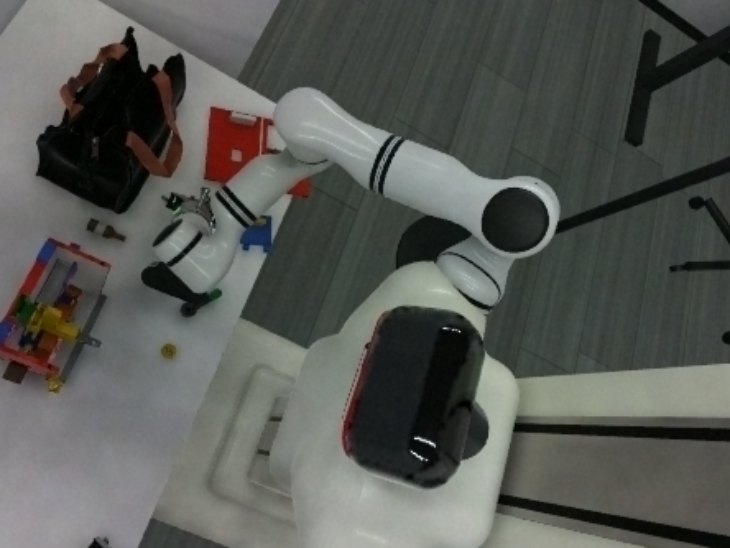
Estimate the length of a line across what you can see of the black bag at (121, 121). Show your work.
True span ≈ 24.7 cm
Edge pixels: (83, 198), (150, 64)
Span in pixels = √((150 - 83)² + (198 - 64)²) = 150 px
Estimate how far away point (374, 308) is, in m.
0.687
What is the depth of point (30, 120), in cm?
104.9
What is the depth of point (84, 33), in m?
1.126
